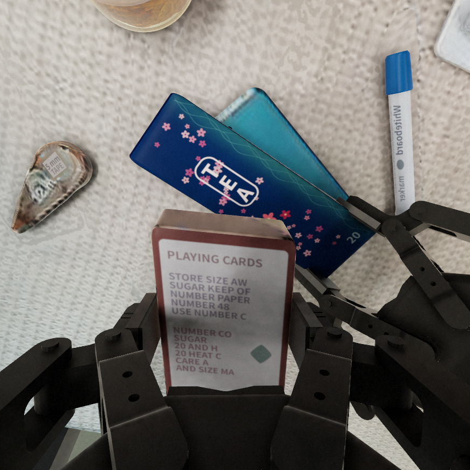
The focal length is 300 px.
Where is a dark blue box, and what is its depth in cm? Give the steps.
Pixel: (221, 187)
Edges: (150, 123), (348, 258)
Size in the image = √((348 − 150)² + (258 − 123)²) = 240 px
Physical size ≈ 16.8 cm
Depth = focal length × physical size ÷ size in the image = 300 × 16.8 ÷ 240 = 21.0 cm
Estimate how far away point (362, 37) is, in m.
0.215
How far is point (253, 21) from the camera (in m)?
0.209
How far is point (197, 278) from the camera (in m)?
0.127
